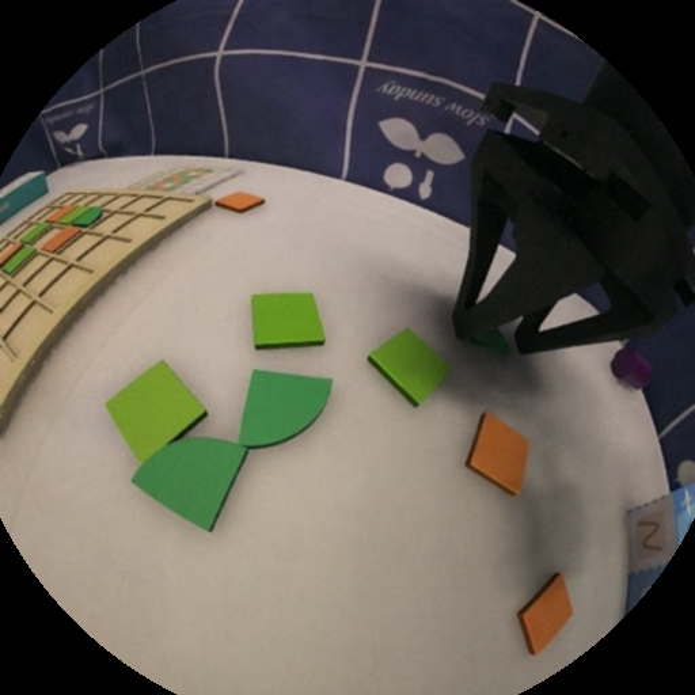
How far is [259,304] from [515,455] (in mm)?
115

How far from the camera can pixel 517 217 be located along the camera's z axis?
56mm

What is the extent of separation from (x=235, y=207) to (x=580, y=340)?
0.679ft

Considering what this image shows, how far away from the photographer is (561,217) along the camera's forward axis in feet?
0.173

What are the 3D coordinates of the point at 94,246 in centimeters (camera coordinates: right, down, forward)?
(-14.2, -5.7, 9.4)

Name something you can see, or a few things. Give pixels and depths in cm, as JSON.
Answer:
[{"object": "loose orange square", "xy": [487, 455], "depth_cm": 8.1}, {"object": "loose quarter circle", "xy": [297, 395], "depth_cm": 7.9}, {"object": "green square tile", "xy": [397, 357], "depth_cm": 9.9}, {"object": "loose green square", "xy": [270, 318], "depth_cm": 9.6}]

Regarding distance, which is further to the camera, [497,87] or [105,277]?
[105,277]

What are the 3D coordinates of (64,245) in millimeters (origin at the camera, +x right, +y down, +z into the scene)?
(-174, -63, 87)

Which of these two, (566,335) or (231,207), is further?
(231,207)

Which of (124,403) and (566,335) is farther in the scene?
(566,335)

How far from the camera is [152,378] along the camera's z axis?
6.8 cm

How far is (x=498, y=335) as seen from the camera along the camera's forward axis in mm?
127

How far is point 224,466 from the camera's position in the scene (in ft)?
0.197

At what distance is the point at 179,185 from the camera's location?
16.8cm

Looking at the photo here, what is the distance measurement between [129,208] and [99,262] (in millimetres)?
72

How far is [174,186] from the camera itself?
6.52 inches

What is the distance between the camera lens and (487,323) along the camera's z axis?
0.090 m
